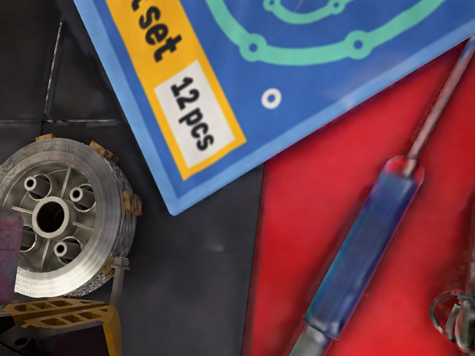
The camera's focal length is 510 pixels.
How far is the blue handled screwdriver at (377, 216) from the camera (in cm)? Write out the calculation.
Real size: about 2.2 cm
Opposite edges: (362, 208), (398, 227)
Apparent size = sqrt((398 - 362)^2 + (227 - 208)^2) = 41 px
Depth = focal length * real size / apparent size = 510 * 2.2 / 41 = 27.4 cm
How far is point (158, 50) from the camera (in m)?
0.363
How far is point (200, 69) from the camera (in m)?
0.350
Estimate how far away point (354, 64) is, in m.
0.320
